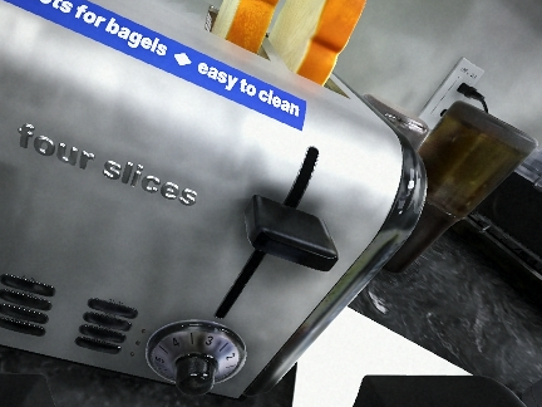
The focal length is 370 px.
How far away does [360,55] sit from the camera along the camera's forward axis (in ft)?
1.748

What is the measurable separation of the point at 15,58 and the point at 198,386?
158 mm

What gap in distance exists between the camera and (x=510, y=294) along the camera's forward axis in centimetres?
63.3

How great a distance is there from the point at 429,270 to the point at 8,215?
545 millimetres

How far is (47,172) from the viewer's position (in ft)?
0.412

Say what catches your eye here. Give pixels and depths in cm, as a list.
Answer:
- black dish rack [528,227]: 63.1 cm

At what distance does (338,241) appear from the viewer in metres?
0.161

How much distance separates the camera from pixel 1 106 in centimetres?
11.1

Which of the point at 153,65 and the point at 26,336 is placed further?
the point at 26,336

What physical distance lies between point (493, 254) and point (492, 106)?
283 millimetres

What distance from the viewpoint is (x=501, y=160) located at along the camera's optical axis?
404mm

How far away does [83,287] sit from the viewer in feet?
0.518

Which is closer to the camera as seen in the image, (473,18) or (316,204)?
(316,204)

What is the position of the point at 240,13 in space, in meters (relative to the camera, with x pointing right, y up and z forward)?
(-0.017, 0.099, 0.192)

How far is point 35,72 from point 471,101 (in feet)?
2.456

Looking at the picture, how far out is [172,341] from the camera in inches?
7.01

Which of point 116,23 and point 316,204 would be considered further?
point 316,204

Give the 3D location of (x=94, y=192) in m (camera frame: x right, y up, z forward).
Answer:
(-0.068, 0.004, 0.133)
